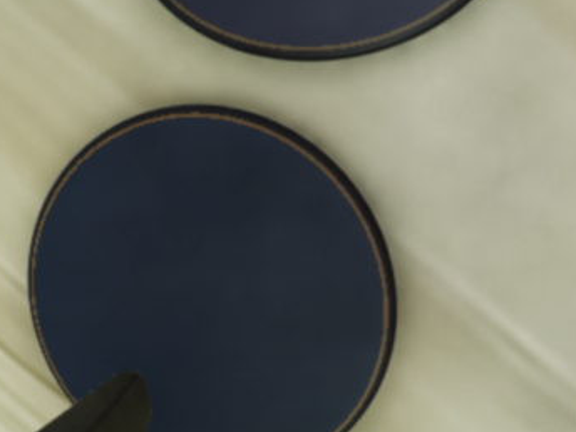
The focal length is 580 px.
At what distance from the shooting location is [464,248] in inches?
5.94

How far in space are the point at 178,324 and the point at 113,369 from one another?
27 mm

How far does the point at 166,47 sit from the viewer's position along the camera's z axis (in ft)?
0.515

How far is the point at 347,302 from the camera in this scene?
15.2 centimetres

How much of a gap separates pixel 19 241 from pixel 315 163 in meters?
0.097

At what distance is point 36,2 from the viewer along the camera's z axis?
162mm

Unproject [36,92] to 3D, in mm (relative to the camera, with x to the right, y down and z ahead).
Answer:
(-77, -38, 165)

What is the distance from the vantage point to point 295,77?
152 millimetres

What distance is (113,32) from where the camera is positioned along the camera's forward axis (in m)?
0.159

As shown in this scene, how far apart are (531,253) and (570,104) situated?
4.2cm

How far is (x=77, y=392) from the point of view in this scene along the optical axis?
170mm

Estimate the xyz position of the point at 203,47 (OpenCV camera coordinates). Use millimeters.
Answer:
(-24, -46, 155)

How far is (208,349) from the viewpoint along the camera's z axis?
0.161 metres

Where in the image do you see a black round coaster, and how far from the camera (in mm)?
(211, 210), 155 mm
